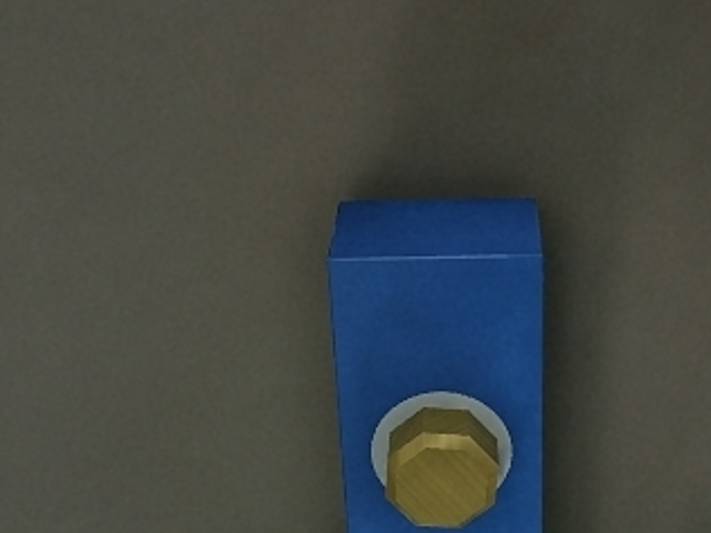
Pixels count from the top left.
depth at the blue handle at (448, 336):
19 centimeters
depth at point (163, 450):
23 centimeters
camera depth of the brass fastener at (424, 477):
19 centimeters
